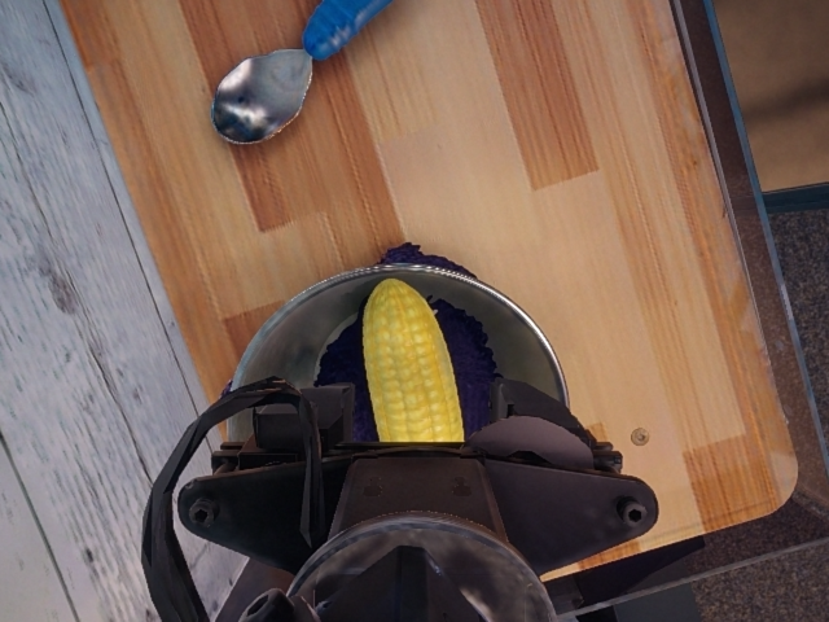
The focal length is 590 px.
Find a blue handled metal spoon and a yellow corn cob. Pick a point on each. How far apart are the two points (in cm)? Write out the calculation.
Blue handled metal spoon: at (249, 103), depth: about 25.0 cm
Yellow corn cob: at (398, 369), depth: about 21.4 cm
Gap across the image: about 12.6 cm
Depth gap = 25.0 - 21.4 = 3.6 cm
Total distance = sqrt(gap across the image^2 + depth gap^2) = sqrt(12.6^2 + 3.6^2) = 13.1 cm
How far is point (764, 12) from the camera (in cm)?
58.3
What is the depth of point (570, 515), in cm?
12.3
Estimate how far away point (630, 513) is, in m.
0.12
